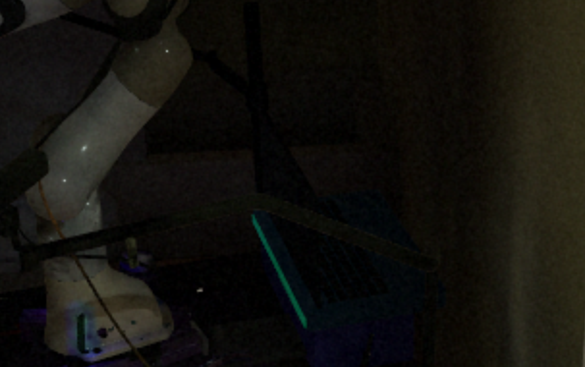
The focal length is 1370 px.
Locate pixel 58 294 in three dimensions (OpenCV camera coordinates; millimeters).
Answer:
(-398, 190, 2349)

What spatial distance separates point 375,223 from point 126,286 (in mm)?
503

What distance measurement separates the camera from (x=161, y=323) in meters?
2.437

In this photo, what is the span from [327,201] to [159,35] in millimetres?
641

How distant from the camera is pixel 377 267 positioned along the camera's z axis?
8.061 ft

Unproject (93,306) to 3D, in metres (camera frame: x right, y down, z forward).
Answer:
(-0.340, 0.210, 2.354)

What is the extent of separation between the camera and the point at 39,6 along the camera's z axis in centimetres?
219.4

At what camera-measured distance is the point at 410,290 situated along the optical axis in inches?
93.84

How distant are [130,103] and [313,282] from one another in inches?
17.42

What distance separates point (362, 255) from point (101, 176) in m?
0.526

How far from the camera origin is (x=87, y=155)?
220.0 centimetres

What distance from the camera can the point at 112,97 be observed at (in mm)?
2190

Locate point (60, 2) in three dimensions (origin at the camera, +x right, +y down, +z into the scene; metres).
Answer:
(-0.366, -0.285, 2.201)

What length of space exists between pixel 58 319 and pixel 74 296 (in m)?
0.060

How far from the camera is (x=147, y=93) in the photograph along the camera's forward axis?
2.189 meters

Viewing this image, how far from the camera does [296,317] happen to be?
2483mm

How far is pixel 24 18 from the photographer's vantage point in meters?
2.187
